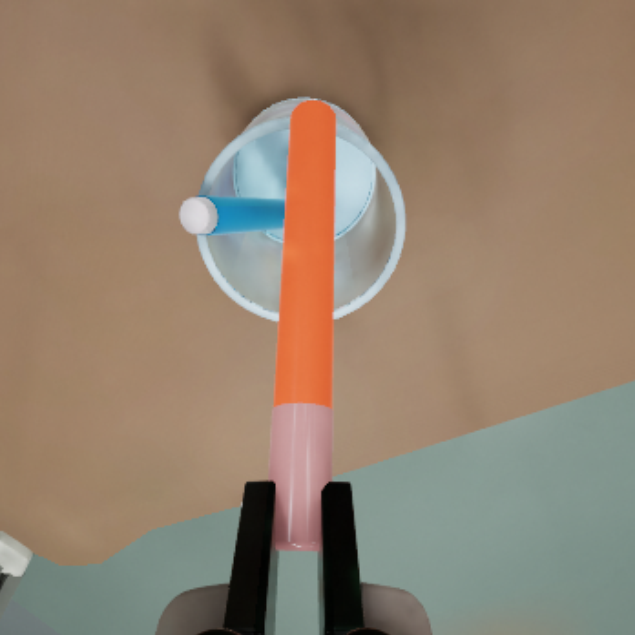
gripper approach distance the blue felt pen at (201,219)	10.3 centimeters
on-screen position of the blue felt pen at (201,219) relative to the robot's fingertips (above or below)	Above
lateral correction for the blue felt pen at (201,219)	Left
